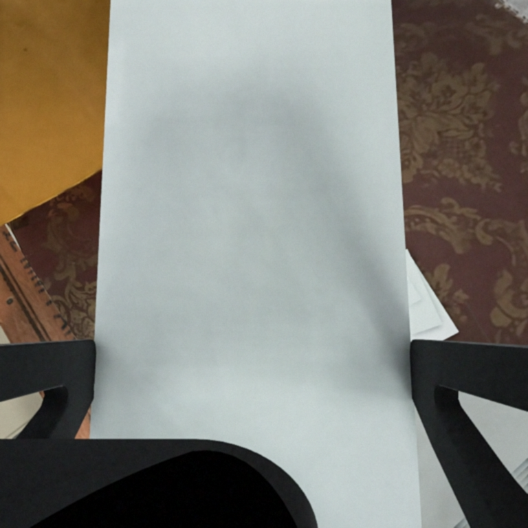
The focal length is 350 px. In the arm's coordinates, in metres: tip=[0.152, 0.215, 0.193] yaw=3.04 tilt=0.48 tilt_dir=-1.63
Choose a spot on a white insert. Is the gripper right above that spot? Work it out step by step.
White insert: pixel (446, 331)
Where the gripper would land: (267, 364)
Error right in the picture ≈ 0.187 m
Error up in the picture ≈ 0.032 m
Picture right, in the arm's axes = (cos(yaw), sin(yaw)) = (cos(3.04), sin(3.04)) = (-0.995, 0.101)
Picture up, in the arm's axes = (-sin(yaw), cos(yaw)) = (-0.101, -0.995)
Move = error right × picture right + error up × picture up = 0.187 × (-0.995, 0.101) + 0.032 × (-0.101, -0.995) = (-0.189, -0.013) m
Target = tip + move = (0.152, 0.215) + (-0.189, -0.013) = (-0.037, 0.202) m
Length of the move = √((-0.189)² + (-0.013)²) = 0.189 m
Lined up (within 0.02 m)? 0.189 ≥ 0.02, so no
